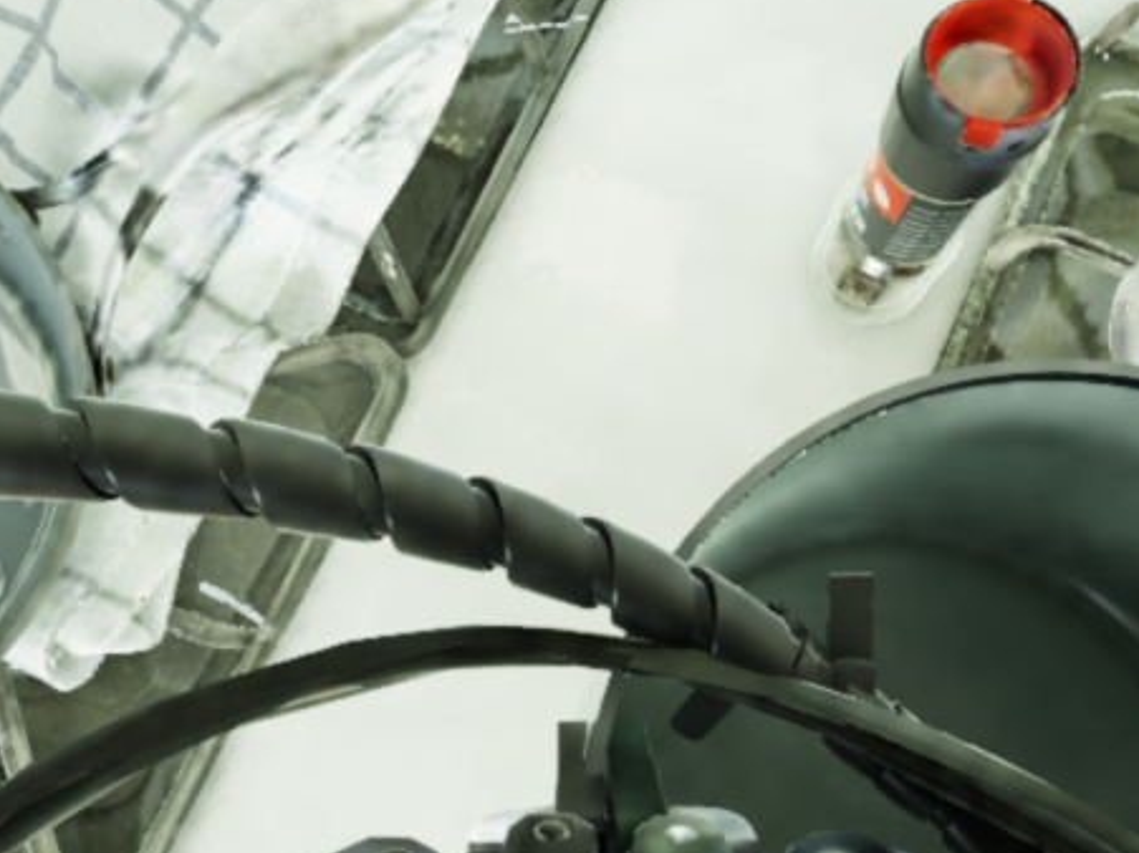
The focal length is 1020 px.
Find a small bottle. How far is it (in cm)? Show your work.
Position in the image: (859, 263)
Edge pixels: (834, 309), (1041, 0)
Size in the image = sqrt((1041 - 834)**2 + (309 - 0)**2) = 372 px
Physical size ~ 11.7 cm
Depth = focal length * physical size / size in the image = 1020 * 11.7 / 372 = 32.1 cm
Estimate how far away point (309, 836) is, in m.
0.34
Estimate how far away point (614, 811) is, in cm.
14.1
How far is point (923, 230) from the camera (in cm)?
30.2
